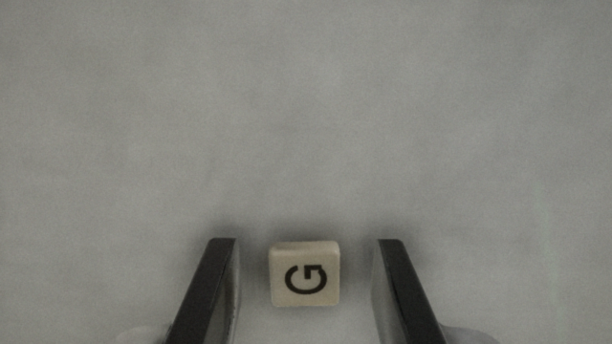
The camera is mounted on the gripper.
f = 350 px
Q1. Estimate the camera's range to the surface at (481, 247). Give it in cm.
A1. Approx. 10.0 cm

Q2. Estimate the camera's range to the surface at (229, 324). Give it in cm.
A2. Approx. 7.5 cm

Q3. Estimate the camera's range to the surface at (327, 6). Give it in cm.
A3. Approx. 7.4 cm

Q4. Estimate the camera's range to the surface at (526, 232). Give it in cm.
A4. Approx. 9.8 cm

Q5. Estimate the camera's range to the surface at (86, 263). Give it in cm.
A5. Approx. 10.1 cm

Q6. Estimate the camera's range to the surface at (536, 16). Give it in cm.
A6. Approx. 7.6 cm

